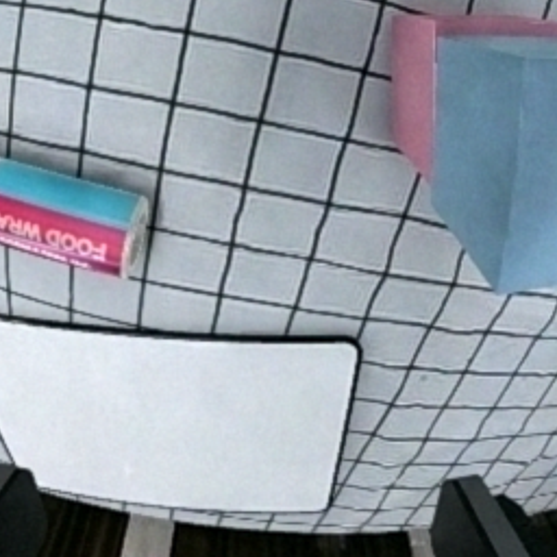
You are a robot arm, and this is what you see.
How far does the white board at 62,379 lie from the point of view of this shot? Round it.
0.34 m
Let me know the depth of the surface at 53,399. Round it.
0.35 m
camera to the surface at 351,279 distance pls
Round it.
0.30 m
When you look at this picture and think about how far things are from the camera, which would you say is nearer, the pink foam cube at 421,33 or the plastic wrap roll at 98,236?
the pink foam cube
